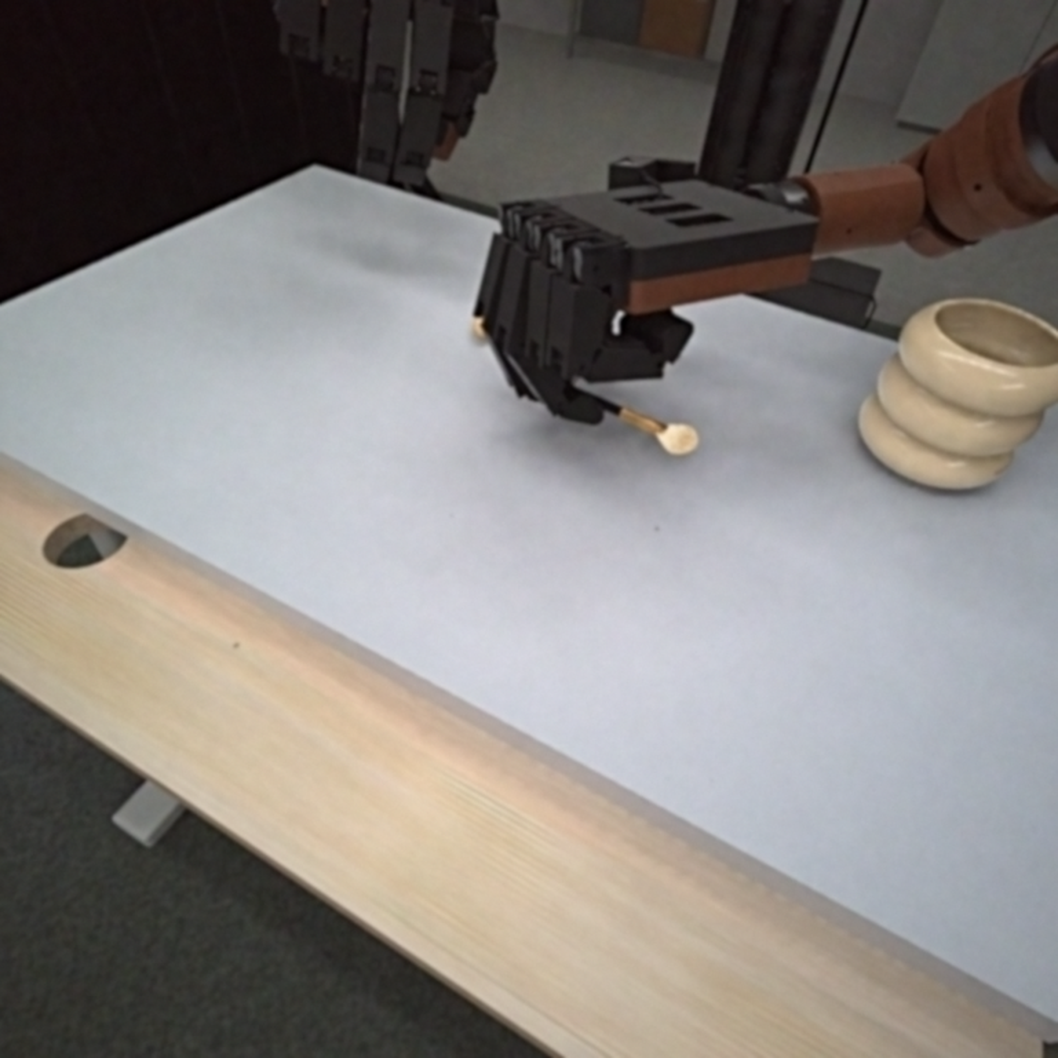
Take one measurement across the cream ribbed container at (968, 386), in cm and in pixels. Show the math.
Real size ≈ 13.5 cm
Edges: (918, 481), (1011, 307)
Size in pixels = √((1011 − 918)² + (481 − 307)²) = 197 px
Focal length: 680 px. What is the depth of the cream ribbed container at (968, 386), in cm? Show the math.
Depth = focal length × real size / size in pixels = 680 × 13.5 / 197 = 46.6 cm
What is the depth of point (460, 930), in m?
0.297
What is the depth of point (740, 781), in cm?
32.8
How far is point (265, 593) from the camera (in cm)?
38.5
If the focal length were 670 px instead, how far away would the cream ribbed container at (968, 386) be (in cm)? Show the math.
Depth = focal length × real size / size in pixels = 670 × 13.5 / 197 = 45.9 cm
